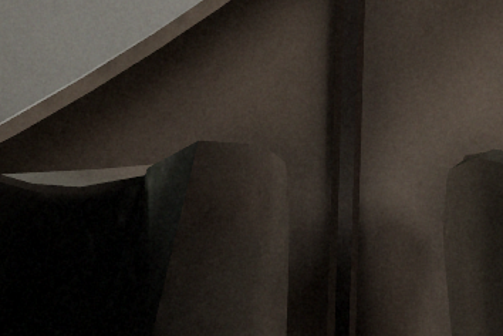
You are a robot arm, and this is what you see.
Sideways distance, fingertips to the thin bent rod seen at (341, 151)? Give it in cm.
left by 0.2 cm
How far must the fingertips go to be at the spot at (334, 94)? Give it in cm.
about 1.6 cm
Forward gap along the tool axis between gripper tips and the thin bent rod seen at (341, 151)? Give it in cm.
about 0.9 cm
